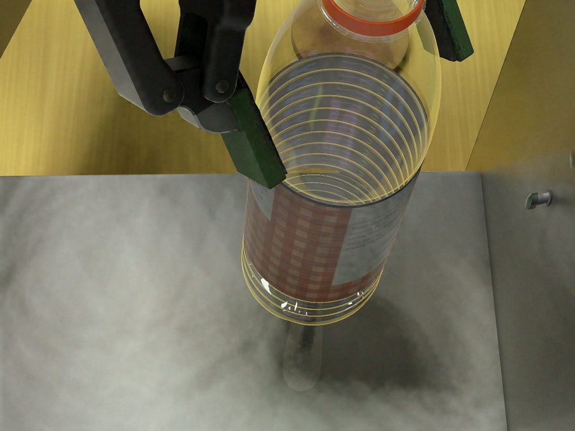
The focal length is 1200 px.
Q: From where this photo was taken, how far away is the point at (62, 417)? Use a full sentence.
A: The camera sees the point at (62, 417) at a depth of 0.510 m.
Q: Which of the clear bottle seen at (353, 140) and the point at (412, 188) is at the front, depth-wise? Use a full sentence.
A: Of the two, the clear bottle seen at (353, 140) and the point at (412, 188), the one nearest the camera is the clear bottle seen at (353, 140).
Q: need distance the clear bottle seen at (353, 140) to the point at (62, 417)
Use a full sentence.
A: The clear bottle seen at (353, 140) and the point at (62, 417) are 0.205 m apart.
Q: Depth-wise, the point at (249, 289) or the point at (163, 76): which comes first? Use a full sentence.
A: Between the point at (249, 289) and the point at (163, 76), the lens is nearest to the point at (163, 76).
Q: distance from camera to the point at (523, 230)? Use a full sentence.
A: The estimated depth of the point at (523, 230) from the camera is 0.480 m.
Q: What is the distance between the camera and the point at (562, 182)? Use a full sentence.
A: The point at (562, 182) has a depth from the camera of 0.421 m.
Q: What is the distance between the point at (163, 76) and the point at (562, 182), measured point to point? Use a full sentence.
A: distance from the point at (163, 76) to the point at (562, 182) is roughly 0.147 m
